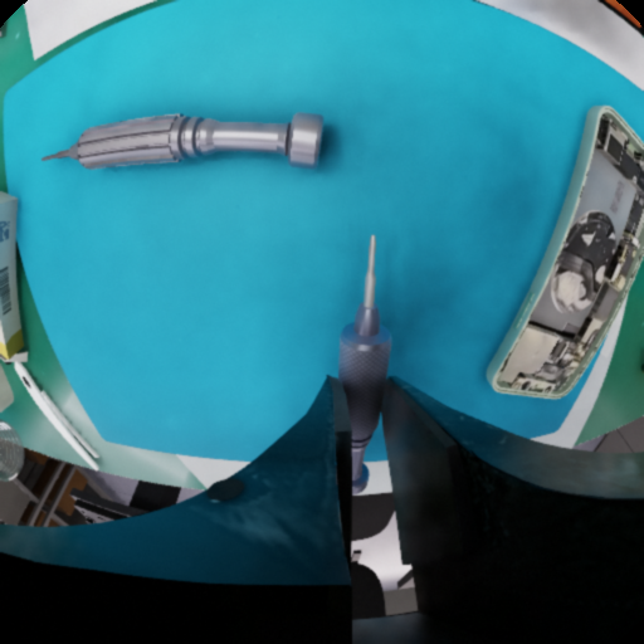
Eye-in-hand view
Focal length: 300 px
- jaw tip to the grey screwdriver @ <123, 138> distance: 11.1 cm
- the opened phone @ <549, 347> lateral side vs the fingertips: right
- gripper advance to level with the opened phone @ <549, 347>: 1.5 cm
